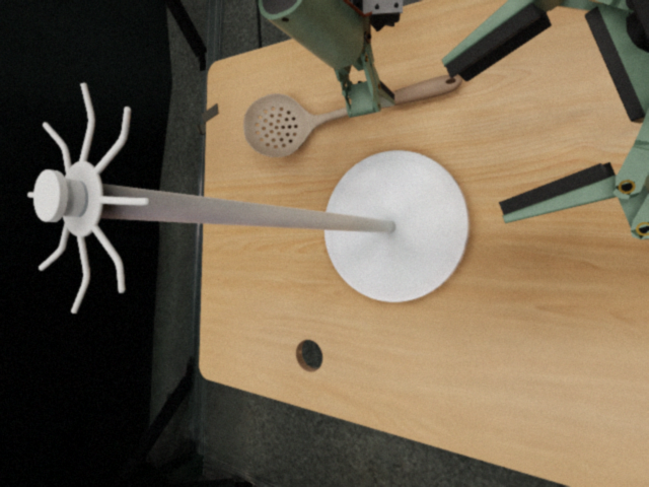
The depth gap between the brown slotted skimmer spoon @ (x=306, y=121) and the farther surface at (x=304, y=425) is 73 cm.
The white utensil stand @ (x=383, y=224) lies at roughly 50 cm from the camera.
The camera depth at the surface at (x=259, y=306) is 67 cm.
